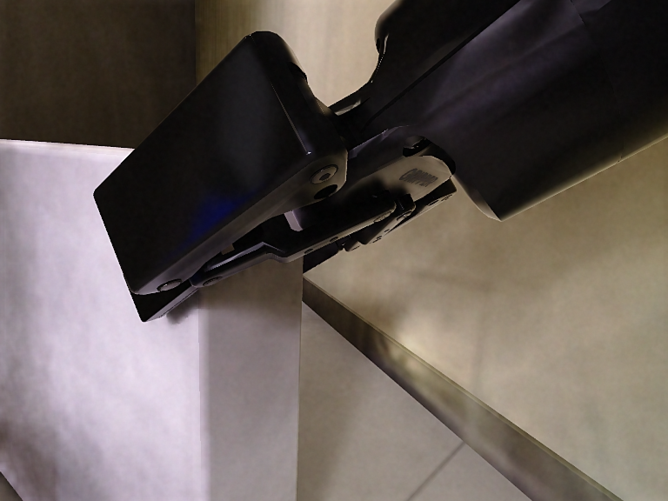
[request] Quick one: the surface at (x=645, y=219) or the surface at (x=547, y=301), which is farther out from the camera? Answer in JSON.
[reply] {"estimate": "surface at (x=547, y=301)"}
[request] Quick one: the surface at (x=380, y=253) or the surface at (x=662, y=233), which is farther out from the camera? Answer in JSON.
[reply] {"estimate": "surface at (x=380, y=253)"}
[request] Quick one: the surface at (x=650, y=125) or the surface at (x=344, y=295), which is farther out from the camera? Answer in JSON.
[reply] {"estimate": "surface at (x=344, y=295)"}
[request] Estimate how far from the lens the surface at (x=242, y=424) is. (Unit: centimetres) Answer in JSON.
[reply] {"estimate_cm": 15.8}
[request] What is the direct line distance between the surface at (x=662, y=233) and the surface at (x=380, y=253), in centimetres? Answer in JSON.
[reply] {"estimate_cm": 33.9}
